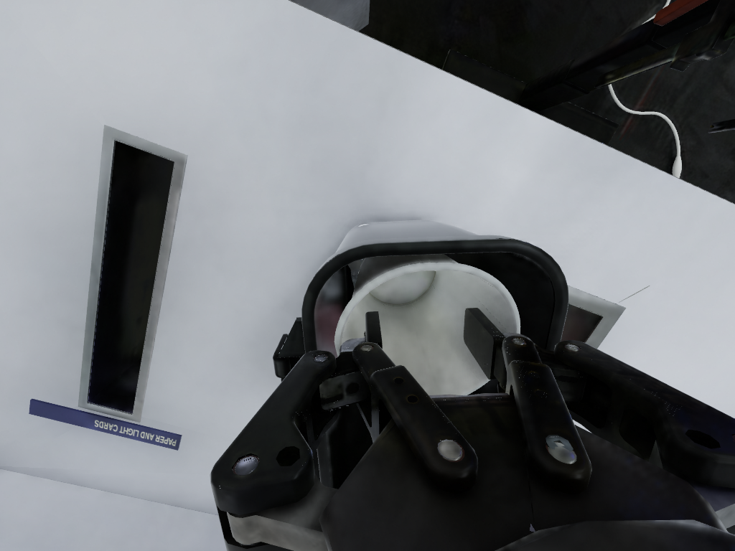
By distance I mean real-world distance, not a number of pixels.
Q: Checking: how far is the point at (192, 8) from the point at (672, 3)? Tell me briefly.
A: Approximately 23.2 inches.
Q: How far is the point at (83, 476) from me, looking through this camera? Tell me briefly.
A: Somewhere near 15.2 inches.
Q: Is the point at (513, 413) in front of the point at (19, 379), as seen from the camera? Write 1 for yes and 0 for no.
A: 1
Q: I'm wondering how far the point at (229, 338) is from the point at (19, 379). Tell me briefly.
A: Approximately 9.8 inches.
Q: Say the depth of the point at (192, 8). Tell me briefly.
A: About 9.2 inches from the camera.
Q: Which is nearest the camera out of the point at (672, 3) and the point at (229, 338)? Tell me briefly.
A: The point at (229, 338), it seems.
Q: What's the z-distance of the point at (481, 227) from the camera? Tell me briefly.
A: Somewhere near 11.6 inches.
